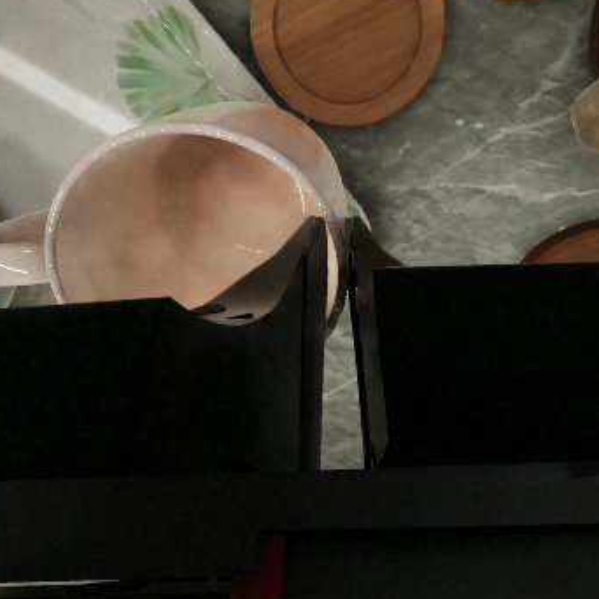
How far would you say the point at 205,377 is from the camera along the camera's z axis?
1.85 inches

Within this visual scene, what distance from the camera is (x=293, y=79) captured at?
0.703 feet

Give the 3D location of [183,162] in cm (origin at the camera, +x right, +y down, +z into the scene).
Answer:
(-4.9, -6.3, 20.3)

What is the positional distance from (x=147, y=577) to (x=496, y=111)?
251 mm

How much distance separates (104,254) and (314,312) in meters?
0.088

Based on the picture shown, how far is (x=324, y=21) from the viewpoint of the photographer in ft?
0.654

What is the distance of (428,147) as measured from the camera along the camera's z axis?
23.7 cm

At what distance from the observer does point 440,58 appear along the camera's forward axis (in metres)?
0.210

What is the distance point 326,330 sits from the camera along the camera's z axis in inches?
5.72

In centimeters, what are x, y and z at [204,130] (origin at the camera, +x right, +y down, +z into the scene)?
(-2.4, -4.5, 11.8)

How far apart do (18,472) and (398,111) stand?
233 mm

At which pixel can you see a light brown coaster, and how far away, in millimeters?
[370,2], 193 millimeters

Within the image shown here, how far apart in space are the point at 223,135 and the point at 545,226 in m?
0.217

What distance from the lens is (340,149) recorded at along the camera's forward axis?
0.242 meters

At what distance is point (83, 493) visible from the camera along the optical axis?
3.1 cm
